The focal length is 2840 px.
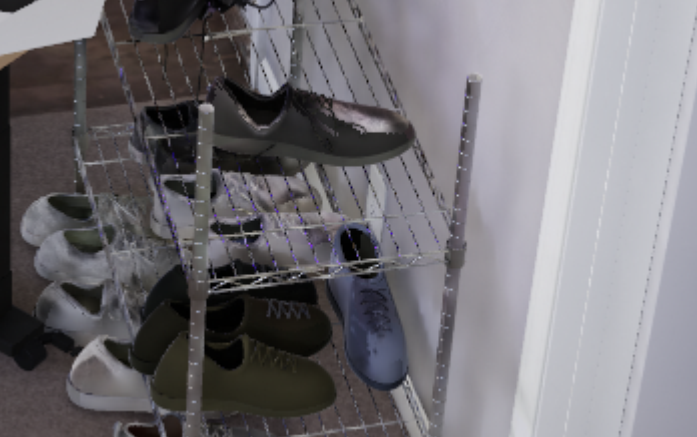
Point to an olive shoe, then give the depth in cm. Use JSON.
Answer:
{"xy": [303, 387], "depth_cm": 438.8}

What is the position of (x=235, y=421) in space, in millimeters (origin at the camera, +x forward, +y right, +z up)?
(4620, -184, -331)

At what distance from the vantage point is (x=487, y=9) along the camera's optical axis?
13.148 feet

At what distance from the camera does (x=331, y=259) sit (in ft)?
15.065

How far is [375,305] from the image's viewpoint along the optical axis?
4.488m

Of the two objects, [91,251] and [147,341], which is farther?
[91,251]

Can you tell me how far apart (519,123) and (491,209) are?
210 mm

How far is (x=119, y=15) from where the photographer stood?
5.471 metres

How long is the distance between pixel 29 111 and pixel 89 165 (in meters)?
0.199

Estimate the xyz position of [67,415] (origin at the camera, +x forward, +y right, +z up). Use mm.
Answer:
(4604, -456, -320)

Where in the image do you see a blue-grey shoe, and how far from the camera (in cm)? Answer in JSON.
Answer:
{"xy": [383, 339], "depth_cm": 446.3}

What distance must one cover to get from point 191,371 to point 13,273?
840 millimetres

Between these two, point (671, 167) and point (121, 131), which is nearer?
point (671, 167)

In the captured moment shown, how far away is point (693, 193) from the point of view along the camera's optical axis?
3.774m

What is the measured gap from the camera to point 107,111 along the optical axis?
17.142 feet

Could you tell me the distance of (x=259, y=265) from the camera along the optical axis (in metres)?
4.546

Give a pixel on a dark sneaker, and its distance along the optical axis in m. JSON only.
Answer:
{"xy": [323, 141], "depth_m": 4.187}

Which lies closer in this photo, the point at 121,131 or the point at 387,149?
the point at 387,149

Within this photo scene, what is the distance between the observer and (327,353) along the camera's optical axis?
476.1 cm

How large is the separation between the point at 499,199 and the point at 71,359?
38.17 inches
